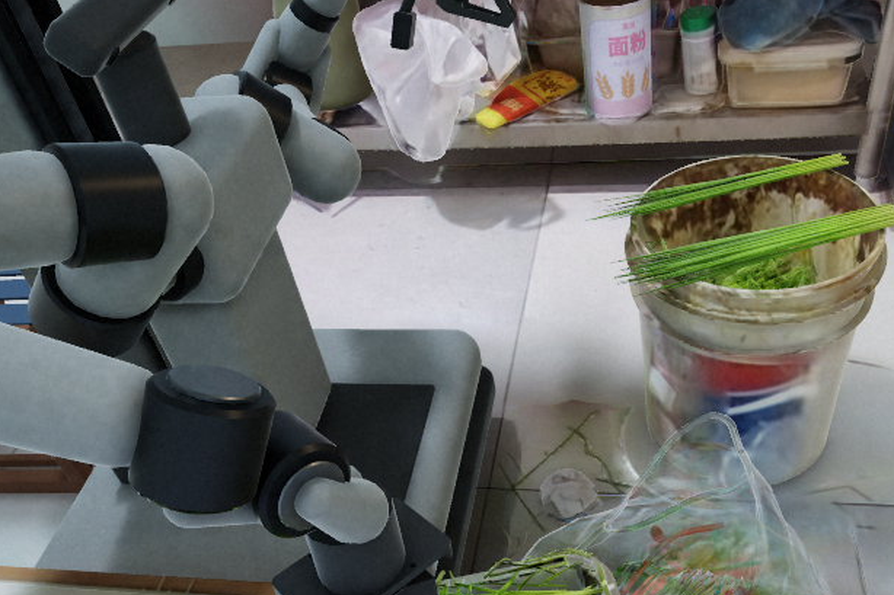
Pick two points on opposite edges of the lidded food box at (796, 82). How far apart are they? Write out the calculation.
True span ≈ 20.8 cm
Edge pixels: (728, 84), (847, 82)
Apparent span = √((847 - 728)² + (84 - 82)²) = 119 px
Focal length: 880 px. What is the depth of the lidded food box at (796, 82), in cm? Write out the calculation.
Distance from the camera = focal length · true span / apparent span = 880 · 20.8 / 119 = 153.8 cm
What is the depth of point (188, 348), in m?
0.885
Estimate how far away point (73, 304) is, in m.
0.711
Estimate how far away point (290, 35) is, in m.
1.171
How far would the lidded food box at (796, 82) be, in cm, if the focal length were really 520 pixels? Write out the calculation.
Distance from the camera = focal length · true span / apparent span = 520 · 20.8 / 119 = 90.9 cm
